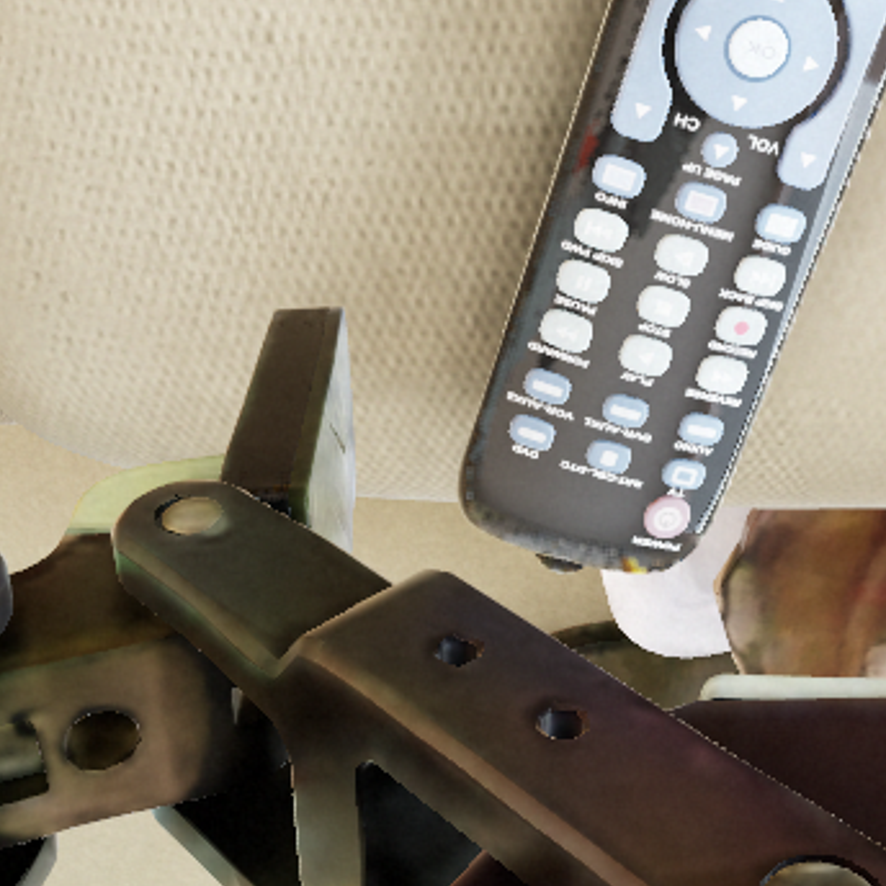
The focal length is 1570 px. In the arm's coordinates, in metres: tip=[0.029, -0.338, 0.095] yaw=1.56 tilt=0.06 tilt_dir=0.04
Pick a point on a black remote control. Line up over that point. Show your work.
Black remote control: at (714, 207)
Spot straight below the gripper: (665, 62)
Error right in the picture: about 0.008 m
Error up in the picture: about -0.023 m
Picture right, in the arm's axes = (cos(yaw), sin(yaw)) = (cos(1.56), sin(1.56)) = (0.011, 1.000)
Picture up, in the arm's axes = (-sin(yaw), cos(yaw)) = (-1.000, 0.011)
Move = error right * picture right + error up * picture up = 0.008 * (0.011, 1.000) + (-0.023) * (-1.000, 0.011) = (0.023, 0.008) m
New position = tip + move = (0.029, -0.338) + (0.023, 0.008) = (0.052, -0.330) m
Distance to move = sqrt(0.023^2 + 0.008^2) = 0.024 m
Already lined up (within 0.02 m)? 0.024 >= 0.02, so no
